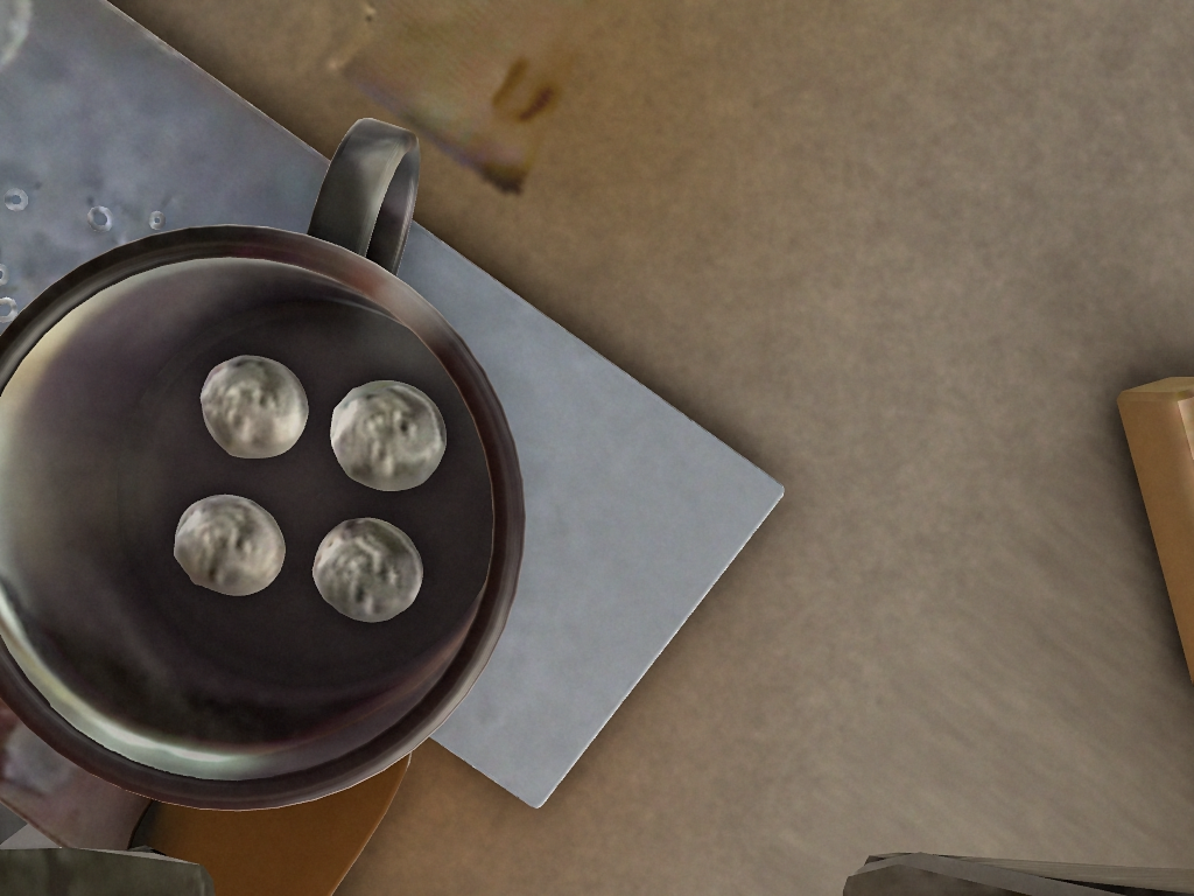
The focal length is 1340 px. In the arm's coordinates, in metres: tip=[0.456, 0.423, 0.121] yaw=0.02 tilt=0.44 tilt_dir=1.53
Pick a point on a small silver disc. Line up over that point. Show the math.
Small silver disc: at (365, 425)
Where the gripper would land: (538, 594)
Gap right in the picture ~ -0.031 m
Gap up in the picture ~ 0.032 m
Picture right, in the arm's axes = (cos(yaw), sin(yaw)) = (cos(0.02), sin(0.02)) = (1.000, 0.020)
Picture up, in the arm's axes = (-sin(yaw), cos(yaw)) = (-0.020, 1.000)
Move = gap right * picture right + gap up * picture up = -0.031 * (1.000, 0.020) + 0.032 * (-0.020, 1.000) = (-0.032, 0.031) m
Target = tip + move = (0.456, 0.423) + (-0.032, 0.031) = (0.424, 0.454) m
Distance to move = sqrt((-0.032)**2 + 0.031**2) = 0.045 m
Lined up before moving (within 0.02 m)? 0.045 >= 0.02, so no
